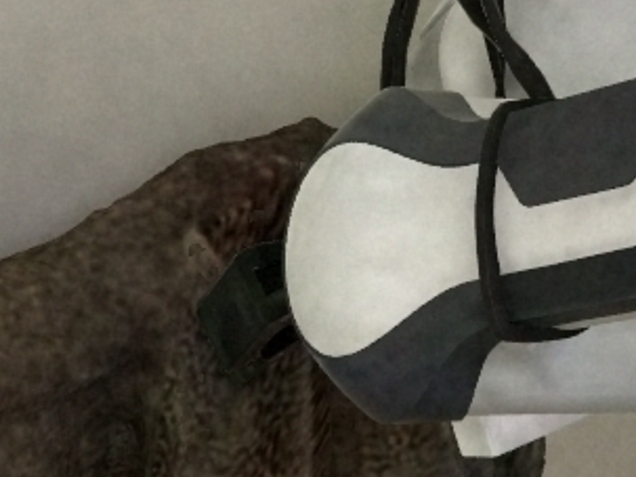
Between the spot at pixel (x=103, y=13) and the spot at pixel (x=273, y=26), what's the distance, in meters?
roughly 0.09 meters

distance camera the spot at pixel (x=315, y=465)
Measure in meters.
roughly 1.19 meters

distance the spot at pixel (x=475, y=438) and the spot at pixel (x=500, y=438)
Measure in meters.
roughly 0.01 meters

